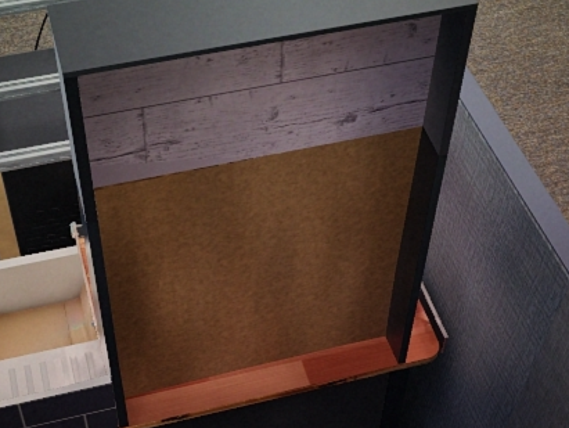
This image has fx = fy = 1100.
Question: For pixel (302,164) and pixel (512,424), whose distance to the camera is larger?
(A) pixel (512,424)
(B) pixel (302,164)
Answer: (A)

Question: Determine whether pixel (175,17) is positioned farther from the camera than pixel (518,417).
(A) Yes
(B) No
Answer: (B)

Question: What depth would a depth sensor at the camera report for pixel (428,346)?
(A) 1.3 metres
(B) 1.9 metres
Answer: (A)

Question: which one is more distant pixel (564,153) or pixel (143,316)
(A) pixel (143,316)
(B) pixel (564,153)
Answer: (B)

Question: How far is it from pixel (143,316) over to pixel (518,417)?
(A) 0.4 metres
(B) 0.8 metres
(C) 3.2 metres
(D) 1.6 metres
Answer: (A)

Question: Taking depth into account, what's the distance between pixel (428,346) and pixel (175,17)?
(A) 4.7 metres
(B) 1.2 metres
(C) 2.4 metres
(D) 0.6 metres
Answer: (D)

